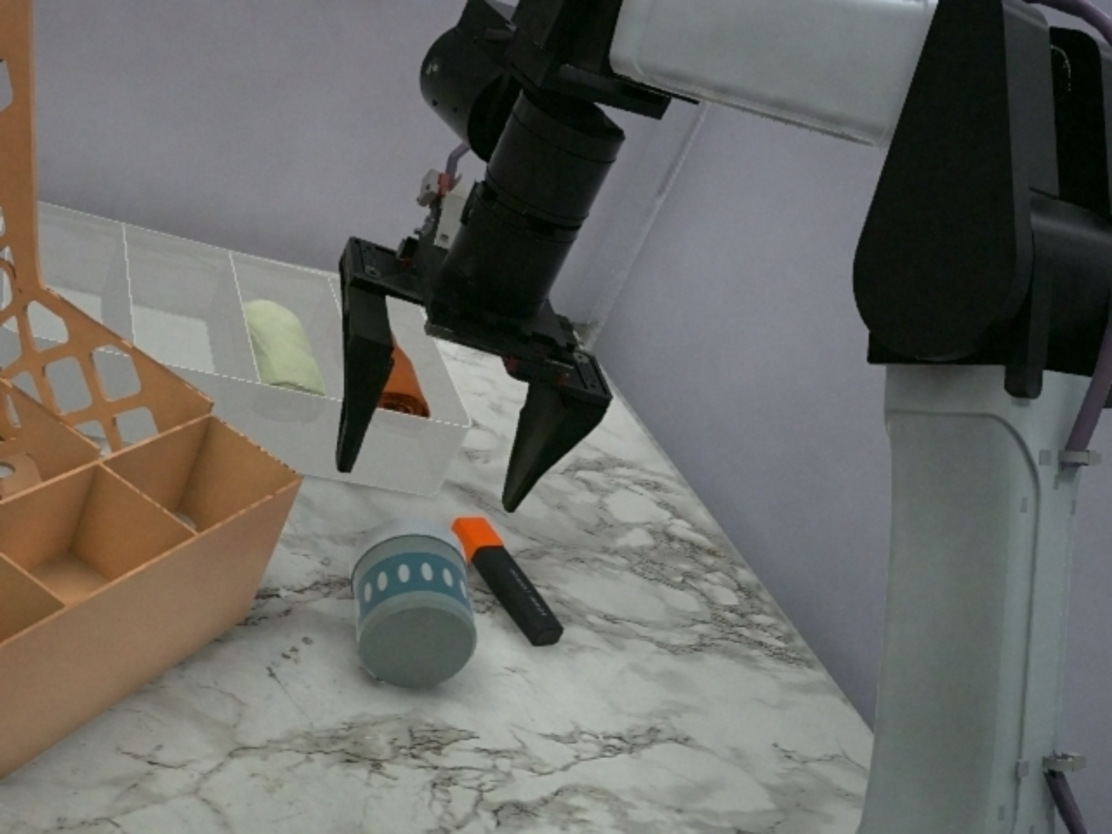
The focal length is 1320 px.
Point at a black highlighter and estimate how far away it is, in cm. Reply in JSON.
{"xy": [542, 622], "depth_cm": 76.9}
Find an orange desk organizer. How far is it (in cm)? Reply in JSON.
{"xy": [87, 605], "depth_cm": 51.7}
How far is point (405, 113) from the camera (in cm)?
104.0
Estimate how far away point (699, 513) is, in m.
1.007
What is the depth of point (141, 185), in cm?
98.8
